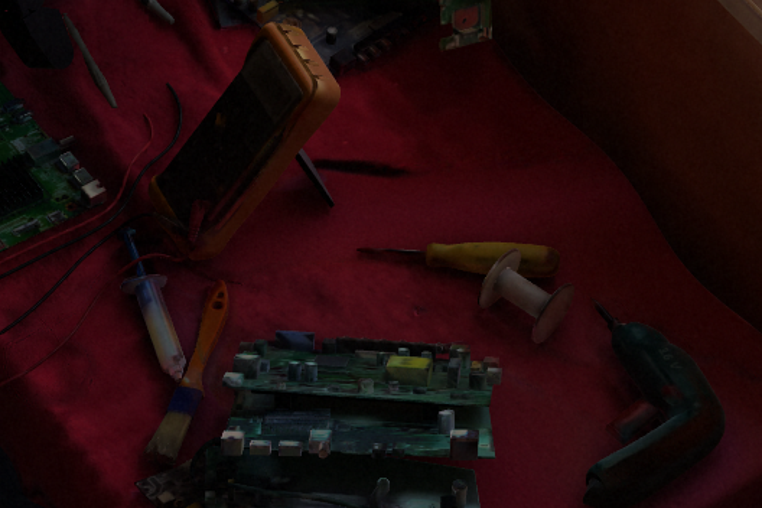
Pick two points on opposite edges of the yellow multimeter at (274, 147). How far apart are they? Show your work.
Actual span ≈ 19.1 cm
Edge pixels: (193, 259), (330, 72)
Span in the image = sqrt((330 - 193)^2 + (259 - 72)^2) = 232 px
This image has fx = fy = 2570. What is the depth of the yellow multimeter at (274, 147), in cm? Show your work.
Depth = focal length * actual span / span in the image = 2570 * 19.1 / 232 = 211.6 cm
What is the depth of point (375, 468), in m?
1.887
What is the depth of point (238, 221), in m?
2.043
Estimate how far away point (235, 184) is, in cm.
201.7
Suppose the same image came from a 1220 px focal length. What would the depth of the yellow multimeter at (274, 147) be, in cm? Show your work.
Depth = focal length * actual span / span in the image = 1220 * 19.1 / 232 = 100.4 cm
